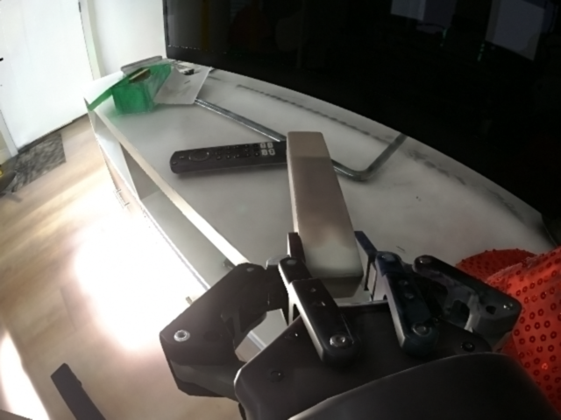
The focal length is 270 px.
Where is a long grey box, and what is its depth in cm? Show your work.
Location: (332, 227)
Endpoints: (293, 222), (347, 206)
Span in pixels = sqrt((347 - 293)^2 + (222 - 206)^2) = 56 px
Physical span ≈ 3.6 cm
Depth = focal length * physical span / span in pixels = 270 * 3.6 / 56 = 17.4 cm
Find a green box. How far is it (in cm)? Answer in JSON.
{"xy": [137, 101], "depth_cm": 45.1}
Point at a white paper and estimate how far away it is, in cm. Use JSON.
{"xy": [188, 92], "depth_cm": 50.3}
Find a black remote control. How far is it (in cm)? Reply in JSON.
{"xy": [255, 154], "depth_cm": 31.3}
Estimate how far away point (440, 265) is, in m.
0.111
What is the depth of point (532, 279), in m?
0.124
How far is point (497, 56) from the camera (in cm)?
19.3
